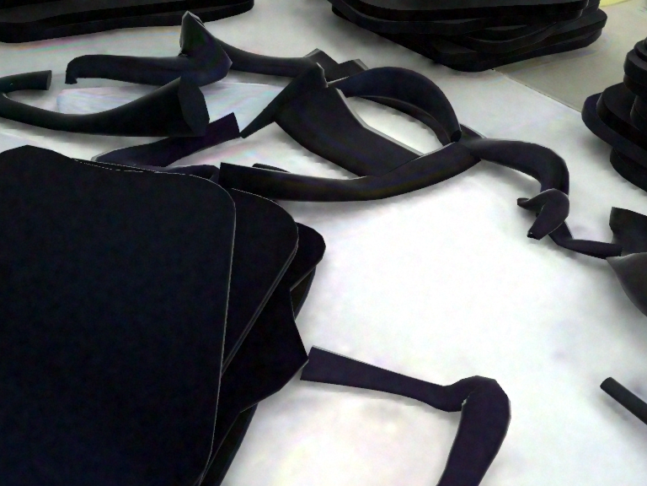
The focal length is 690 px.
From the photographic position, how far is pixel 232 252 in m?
0.205

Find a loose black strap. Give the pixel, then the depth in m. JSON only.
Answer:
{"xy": [477, 400], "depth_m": 0.172}

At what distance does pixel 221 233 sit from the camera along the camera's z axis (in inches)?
8.26

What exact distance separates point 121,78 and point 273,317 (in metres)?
0.162

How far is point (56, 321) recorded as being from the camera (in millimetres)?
176

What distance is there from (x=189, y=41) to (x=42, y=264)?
0.160 metres

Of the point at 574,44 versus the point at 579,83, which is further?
the point at 574,44

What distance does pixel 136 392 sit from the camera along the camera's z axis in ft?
0.524

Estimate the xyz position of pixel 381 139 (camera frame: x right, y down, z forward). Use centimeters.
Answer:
(2.4, -4.4, 29.0)

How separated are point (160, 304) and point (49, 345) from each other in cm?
2.8

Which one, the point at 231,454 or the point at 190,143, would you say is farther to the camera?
the point at 190,143

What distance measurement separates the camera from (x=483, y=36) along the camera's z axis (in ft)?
1.155

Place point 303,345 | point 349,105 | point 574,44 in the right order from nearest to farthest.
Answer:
point 303,345, point 349,105, point 574,44

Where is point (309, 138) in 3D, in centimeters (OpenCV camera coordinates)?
(-0.6, -4.3, 28.4)

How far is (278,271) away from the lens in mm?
206

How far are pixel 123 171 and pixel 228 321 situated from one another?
7.6 centimetres

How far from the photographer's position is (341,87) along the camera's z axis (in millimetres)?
313

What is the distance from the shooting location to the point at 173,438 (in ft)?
0.494
